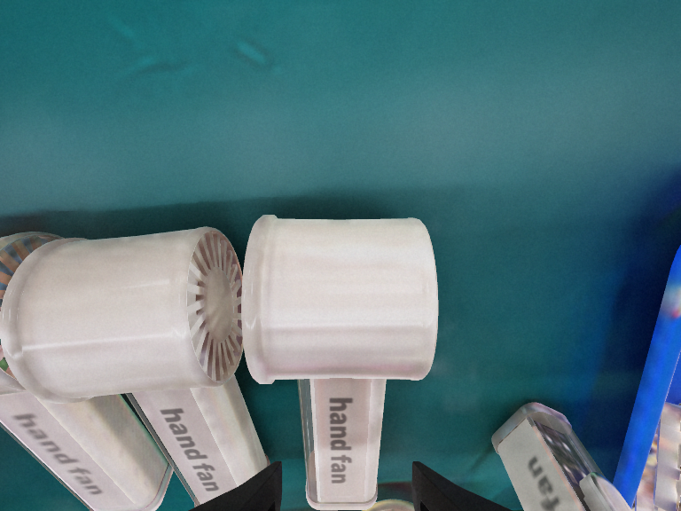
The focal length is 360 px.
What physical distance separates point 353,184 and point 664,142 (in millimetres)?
121

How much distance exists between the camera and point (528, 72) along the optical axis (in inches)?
5.13

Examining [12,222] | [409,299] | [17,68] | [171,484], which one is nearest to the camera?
[409,299]

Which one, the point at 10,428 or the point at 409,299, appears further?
the point at 10,428

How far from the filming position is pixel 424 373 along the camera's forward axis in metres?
0.115

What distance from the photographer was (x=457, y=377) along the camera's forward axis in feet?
0.617

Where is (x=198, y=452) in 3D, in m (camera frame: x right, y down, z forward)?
(-0.062, 0.086, 0.159)

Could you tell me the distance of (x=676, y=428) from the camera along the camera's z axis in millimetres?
170

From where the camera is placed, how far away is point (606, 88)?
132mm

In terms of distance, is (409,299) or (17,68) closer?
(409,299)

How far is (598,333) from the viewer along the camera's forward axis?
0.580 ft

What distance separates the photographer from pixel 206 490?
17.5 cm

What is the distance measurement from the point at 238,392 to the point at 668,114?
0.684ft

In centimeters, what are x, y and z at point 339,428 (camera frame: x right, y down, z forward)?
(-0.1, 7.2, 15.1)

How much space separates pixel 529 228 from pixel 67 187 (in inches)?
7.55

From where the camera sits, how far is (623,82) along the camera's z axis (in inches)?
5.18

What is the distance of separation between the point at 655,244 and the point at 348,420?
0.499ft
